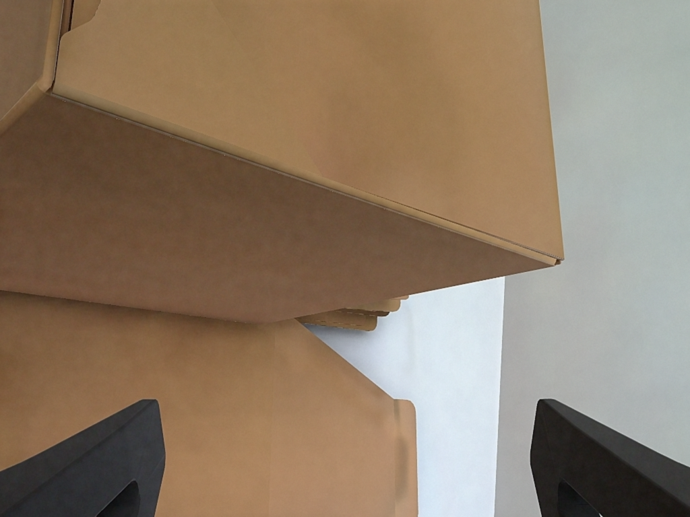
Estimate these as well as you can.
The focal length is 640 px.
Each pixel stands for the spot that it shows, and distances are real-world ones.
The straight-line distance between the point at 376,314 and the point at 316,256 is 186 mm.
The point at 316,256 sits 185 mm from the camera.
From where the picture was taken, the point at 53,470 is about 78 mm away.
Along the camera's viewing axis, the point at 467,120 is 174 mm out.
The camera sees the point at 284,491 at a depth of 296 mm.
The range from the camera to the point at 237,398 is 289 mm.
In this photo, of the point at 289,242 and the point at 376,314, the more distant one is the point at 376,314.
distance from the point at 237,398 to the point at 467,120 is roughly 173 mm
